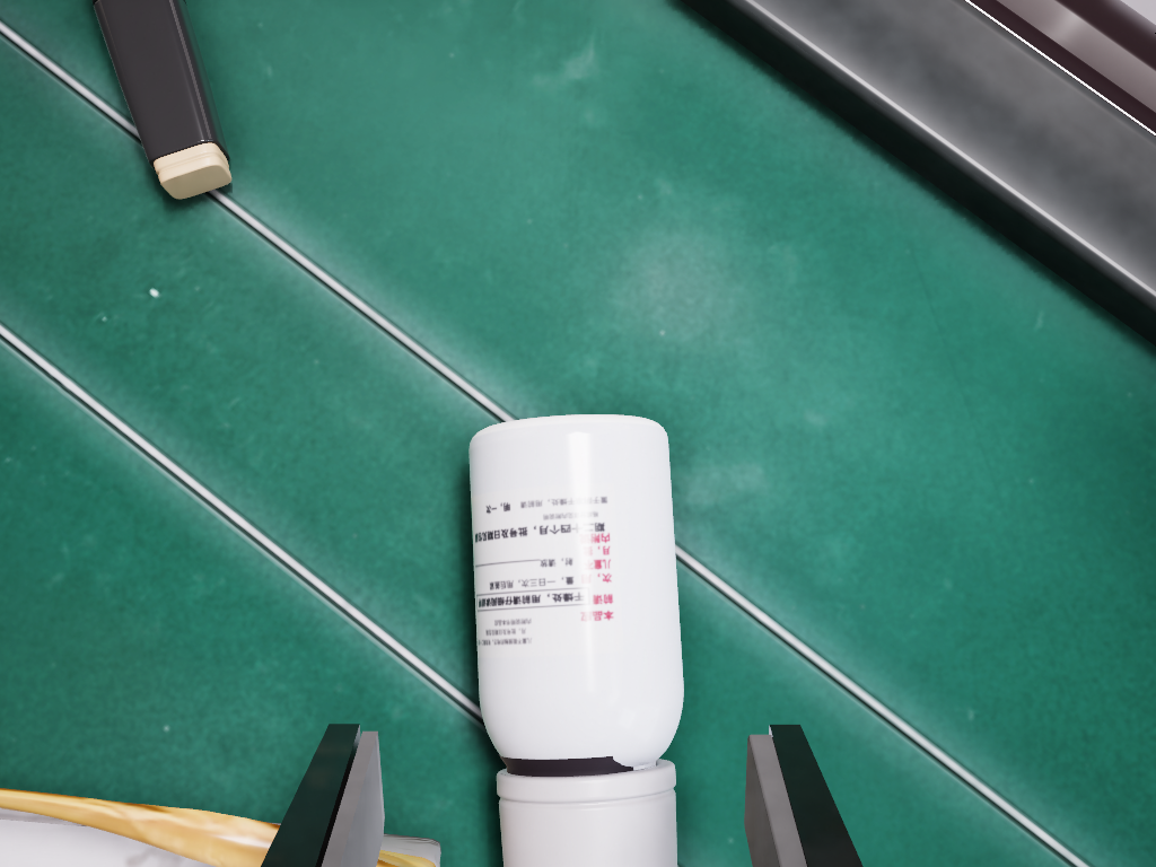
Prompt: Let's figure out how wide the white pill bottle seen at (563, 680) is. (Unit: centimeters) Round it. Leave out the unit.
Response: 3

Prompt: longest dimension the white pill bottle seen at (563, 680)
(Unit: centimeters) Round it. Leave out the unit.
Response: 6

